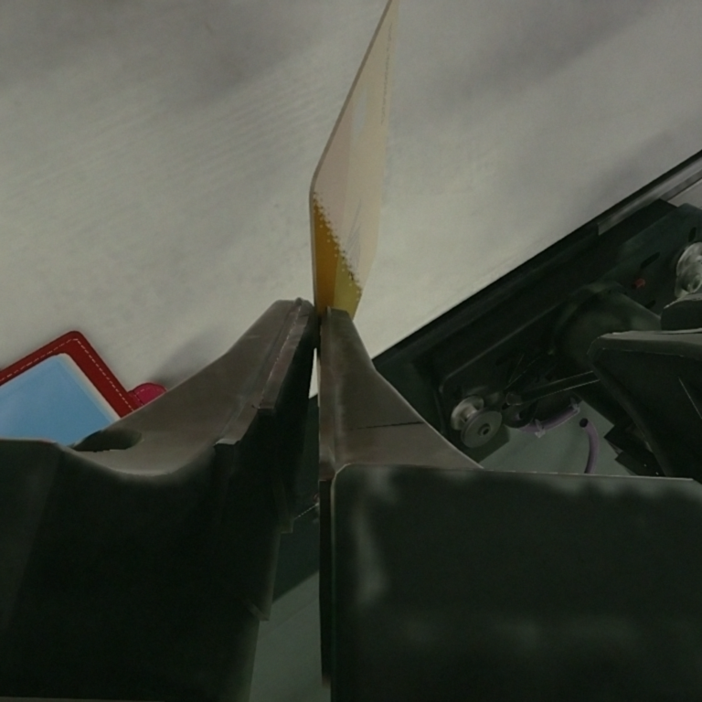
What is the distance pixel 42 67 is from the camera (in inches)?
8.56

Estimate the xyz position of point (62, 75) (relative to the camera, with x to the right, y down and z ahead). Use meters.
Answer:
(-0.092, -0.088, 0.222)

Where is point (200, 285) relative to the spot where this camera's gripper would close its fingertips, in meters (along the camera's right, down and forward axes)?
(-0.056, -0.016, 0.146)

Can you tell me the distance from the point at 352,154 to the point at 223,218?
15.9 cm

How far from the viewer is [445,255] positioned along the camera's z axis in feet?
1.163

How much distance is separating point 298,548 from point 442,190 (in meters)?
0.232

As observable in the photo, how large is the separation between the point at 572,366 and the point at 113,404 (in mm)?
241

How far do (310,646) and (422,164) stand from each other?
355 mm

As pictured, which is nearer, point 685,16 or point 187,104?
point 187,104

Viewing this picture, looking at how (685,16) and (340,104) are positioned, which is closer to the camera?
(340,104)

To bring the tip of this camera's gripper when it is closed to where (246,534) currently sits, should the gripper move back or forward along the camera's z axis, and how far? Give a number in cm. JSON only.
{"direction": "back", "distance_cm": 5.4}

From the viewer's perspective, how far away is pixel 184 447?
74 millimetres

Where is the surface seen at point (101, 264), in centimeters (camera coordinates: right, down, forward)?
(-9.5, -3.3, 26.3)

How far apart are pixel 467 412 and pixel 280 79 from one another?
0.689 ft

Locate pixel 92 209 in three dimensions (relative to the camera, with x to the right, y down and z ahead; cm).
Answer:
(-9.3, -5.1, 25.0)

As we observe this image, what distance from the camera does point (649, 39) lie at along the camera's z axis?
345mm

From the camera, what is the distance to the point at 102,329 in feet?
0.912

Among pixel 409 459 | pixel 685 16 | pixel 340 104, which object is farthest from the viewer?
pixel 685 16

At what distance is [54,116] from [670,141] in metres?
0.331

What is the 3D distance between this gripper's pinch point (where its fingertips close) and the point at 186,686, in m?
0.087

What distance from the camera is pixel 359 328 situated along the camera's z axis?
13.84 inches

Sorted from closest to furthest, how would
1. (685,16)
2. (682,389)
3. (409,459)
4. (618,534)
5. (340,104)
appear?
1. (618,534)
2. (409,459)
3. (682,389)
4. (340,104)
5. (685,16)

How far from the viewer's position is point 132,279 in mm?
273

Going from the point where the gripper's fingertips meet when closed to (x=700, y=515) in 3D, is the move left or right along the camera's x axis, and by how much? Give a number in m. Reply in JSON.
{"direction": "right", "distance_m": 0.025}

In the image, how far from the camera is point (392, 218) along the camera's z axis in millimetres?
323

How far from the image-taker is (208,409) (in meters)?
0.089
